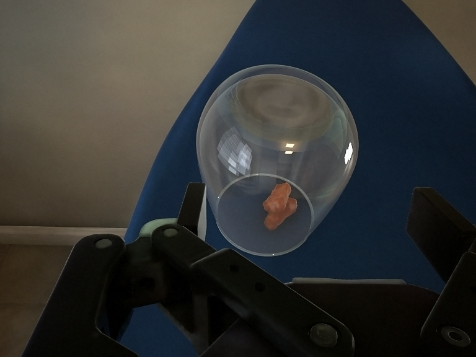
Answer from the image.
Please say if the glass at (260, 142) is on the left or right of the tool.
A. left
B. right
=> A. left
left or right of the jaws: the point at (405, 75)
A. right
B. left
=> A. right
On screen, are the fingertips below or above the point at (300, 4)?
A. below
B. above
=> A. below
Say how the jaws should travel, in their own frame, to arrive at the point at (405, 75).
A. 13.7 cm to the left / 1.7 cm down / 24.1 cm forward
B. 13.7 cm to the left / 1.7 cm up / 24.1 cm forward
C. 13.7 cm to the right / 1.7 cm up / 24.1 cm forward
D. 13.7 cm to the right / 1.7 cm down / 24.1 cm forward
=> C. 13.7 cm to the right / 1.7 cm up / 24.1 cm forward
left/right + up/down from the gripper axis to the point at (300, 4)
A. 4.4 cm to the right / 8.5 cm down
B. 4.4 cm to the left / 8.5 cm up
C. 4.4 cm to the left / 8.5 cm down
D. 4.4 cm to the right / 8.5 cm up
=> D. 4.4 cm to the right / 8.5 cm up
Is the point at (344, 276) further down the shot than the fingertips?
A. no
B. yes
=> B. yes
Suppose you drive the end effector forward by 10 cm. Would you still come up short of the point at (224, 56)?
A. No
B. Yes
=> B. Yes
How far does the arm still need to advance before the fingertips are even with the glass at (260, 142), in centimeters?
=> 1.1 cm
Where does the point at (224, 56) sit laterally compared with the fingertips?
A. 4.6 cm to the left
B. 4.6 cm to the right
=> A. 4.6 cm to the left
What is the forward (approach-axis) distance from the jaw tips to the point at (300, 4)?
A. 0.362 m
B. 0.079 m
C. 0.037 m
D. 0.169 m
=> A. 0.362 m
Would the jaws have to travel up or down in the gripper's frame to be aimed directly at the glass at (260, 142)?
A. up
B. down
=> A. up
